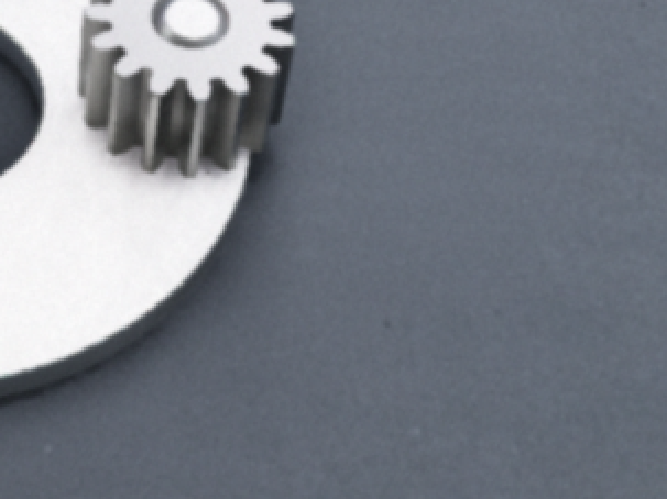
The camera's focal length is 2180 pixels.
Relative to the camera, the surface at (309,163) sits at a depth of 45.8 centimeters.
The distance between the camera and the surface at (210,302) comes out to 43.4 centimeters.
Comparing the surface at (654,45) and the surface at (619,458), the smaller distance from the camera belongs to the surface at (619,458).
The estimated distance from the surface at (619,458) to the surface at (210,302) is 8.6 centimeters.
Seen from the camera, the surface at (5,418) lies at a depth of 41.2 centimeters.
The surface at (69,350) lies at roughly 41.4 centimeters from the camera.
